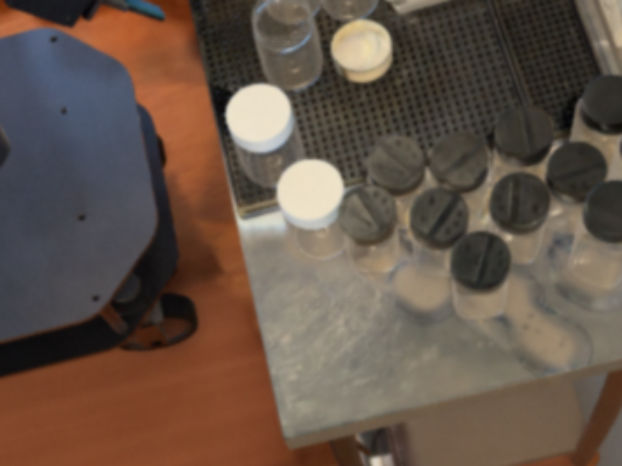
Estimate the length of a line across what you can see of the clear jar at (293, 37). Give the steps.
True span: about 5.9 cm
Opposite edges: (257, 47), (316, 32)
Span in the image = sqrt((316 - 257)^2 + (47 - 32)^2) = 61 px
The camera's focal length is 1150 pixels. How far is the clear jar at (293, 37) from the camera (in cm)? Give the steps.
Distance from the camera = focal length * true span / span in the image = 1150 * 5.9 / 61 = 111.2 cm
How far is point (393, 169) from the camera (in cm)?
104.6
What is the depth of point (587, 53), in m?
1.156
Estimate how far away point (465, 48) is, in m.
1.176
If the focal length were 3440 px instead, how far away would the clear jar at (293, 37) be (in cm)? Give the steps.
Distance from the camera = focal length * true span / span in the image = 3440 * 5.9 / 61 = 332.7 cm
